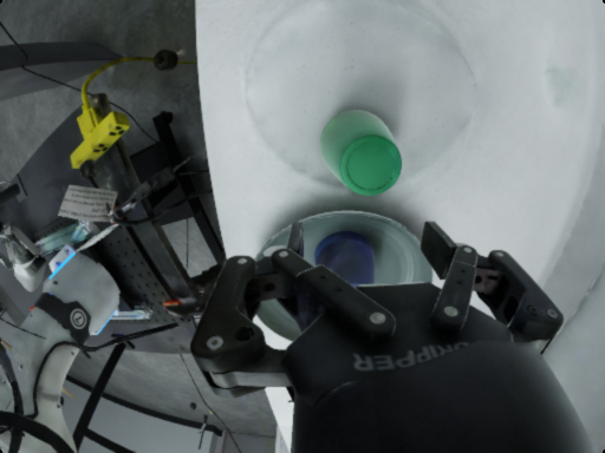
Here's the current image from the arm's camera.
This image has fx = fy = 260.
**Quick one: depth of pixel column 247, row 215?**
Roughly 12.2 in.

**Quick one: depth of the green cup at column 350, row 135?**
Roughly 7.7 in.

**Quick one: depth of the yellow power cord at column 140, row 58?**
Roughly 15.2 in.

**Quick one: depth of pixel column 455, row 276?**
Roughly 3.5 in.

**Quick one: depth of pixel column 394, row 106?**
Roughly 9.4 in.

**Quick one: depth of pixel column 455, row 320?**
Roughly 2.7 in.

